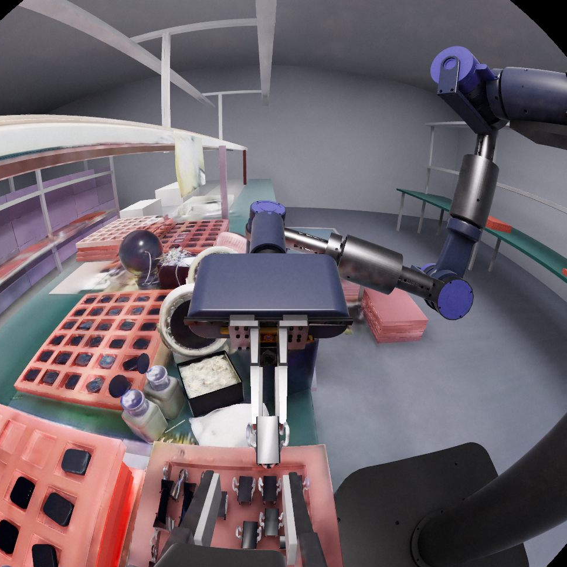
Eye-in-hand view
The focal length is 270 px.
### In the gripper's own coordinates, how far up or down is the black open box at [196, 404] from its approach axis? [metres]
0.079 meters down.

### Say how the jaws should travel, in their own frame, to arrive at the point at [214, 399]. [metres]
0.083 meters to the left, then 0.071 meters down, then 0.316 meters forward.

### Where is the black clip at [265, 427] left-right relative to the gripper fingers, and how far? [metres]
0.007 meters to the right.

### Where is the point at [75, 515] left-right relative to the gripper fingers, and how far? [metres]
0.197 meters to the left.

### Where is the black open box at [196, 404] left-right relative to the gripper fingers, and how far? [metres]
0.112 meters to the left.

